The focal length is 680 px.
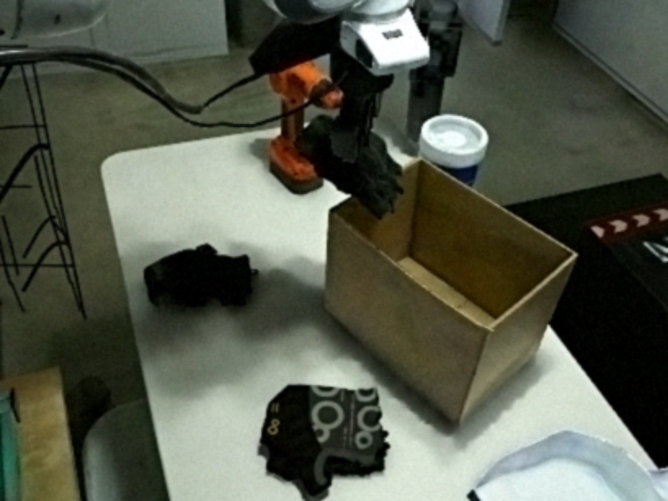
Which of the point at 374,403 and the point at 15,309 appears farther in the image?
the point at 15,309

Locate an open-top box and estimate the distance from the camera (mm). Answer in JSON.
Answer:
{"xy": [492, 345], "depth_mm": 825}

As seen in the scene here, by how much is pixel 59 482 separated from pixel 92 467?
0.509 ft

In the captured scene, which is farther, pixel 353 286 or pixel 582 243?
pixel 582 243

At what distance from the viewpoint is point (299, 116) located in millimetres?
1205

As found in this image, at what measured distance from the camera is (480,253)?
1012mm

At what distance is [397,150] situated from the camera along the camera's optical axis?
1.396 meters

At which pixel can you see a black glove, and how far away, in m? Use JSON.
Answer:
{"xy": [316, 149], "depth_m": 0.856}

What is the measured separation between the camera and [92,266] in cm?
231.6

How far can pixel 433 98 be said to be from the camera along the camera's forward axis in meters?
1.276

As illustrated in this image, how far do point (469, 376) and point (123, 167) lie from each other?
0.798m

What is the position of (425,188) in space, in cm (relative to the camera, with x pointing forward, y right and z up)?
(103.3, 14.1, 9.5)

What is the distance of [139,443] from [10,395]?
228 mm

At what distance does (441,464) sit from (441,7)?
0.753 meters

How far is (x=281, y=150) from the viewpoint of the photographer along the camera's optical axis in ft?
4.156

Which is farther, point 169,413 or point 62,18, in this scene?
point 169,413

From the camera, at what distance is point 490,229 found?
97.2 centimetres

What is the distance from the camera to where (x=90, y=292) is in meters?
2.235

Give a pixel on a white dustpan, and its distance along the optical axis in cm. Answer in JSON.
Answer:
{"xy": [559, 492], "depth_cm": 87.6}

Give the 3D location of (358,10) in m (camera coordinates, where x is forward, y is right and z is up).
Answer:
(0.677, 0.025, 0.242)
